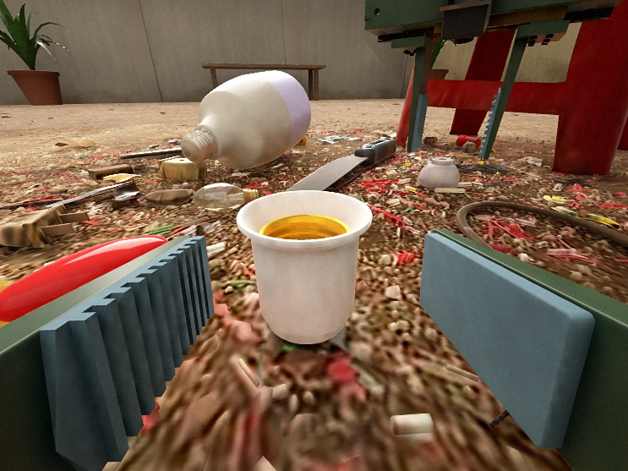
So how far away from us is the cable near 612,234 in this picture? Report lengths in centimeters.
15.2cm.
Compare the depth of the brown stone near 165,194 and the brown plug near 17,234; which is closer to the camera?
The brown plug.
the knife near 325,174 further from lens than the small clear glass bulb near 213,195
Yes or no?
Yes.
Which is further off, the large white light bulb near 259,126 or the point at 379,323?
The large white light bulb near 259,126.
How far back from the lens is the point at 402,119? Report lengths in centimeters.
42.0cm.
